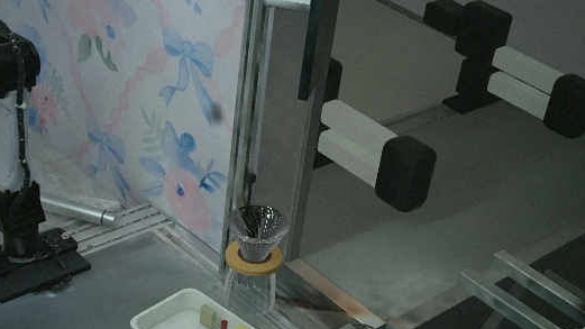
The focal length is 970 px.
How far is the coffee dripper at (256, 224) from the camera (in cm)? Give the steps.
True size ≈ 10.8 cm
Opposite edges: (228, 224), (290, 224)
Apparent size = 290 − 228 = 62 px
Distance = focal length × true size ÷ apparent size = 970 × 10.8 ÷ 62 = 169.0 cm
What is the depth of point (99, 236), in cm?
188.1
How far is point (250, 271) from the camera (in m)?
1.668
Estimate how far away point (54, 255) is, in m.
1.762
